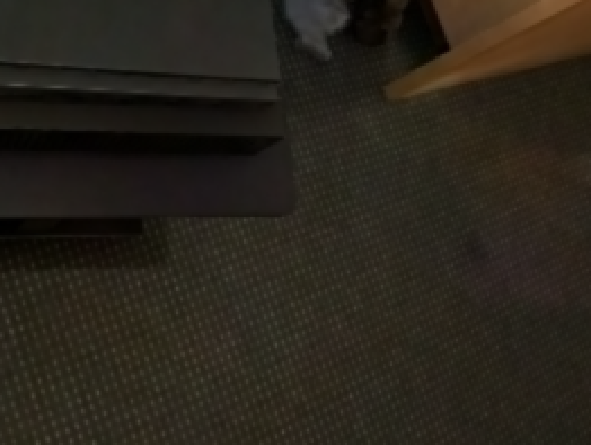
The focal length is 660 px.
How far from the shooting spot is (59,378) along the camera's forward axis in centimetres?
142.2

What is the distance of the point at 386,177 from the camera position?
2.080 m

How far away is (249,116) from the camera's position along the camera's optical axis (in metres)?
0.896

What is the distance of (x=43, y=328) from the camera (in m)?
1.421

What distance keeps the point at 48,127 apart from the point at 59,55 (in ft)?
0.282

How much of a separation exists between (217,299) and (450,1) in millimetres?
1040

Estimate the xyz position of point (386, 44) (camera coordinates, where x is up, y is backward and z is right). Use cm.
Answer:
(57.2, -219.5, 27.0)

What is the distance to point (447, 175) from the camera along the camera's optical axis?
222.1 centimetres

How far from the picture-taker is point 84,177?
0.848m

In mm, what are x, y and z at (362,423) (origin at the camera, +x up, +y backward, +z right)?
(-534, -1853, 158)

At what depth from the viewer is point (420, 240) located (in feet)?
6.896

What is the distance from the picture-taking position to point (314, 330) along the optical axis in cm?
182.7

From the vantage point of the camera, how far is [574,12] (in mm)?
1759

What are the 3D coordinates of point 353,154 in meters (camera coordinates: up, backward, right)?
(0.203, -2.025, 0.152)

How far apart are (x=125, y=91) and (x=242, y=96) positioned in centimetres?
16.2

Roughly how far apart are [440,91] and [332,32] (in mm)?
466
